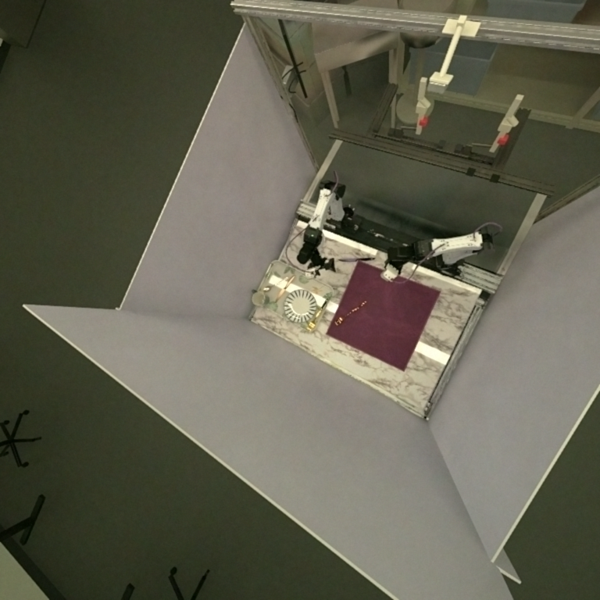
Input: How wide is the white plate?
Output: about 0.2 m
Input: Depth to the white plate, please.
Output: about 1.8 m
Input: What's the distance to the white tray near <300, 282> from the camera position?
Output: about 1.8 m
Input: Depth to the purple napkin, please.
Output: about 1.6 m
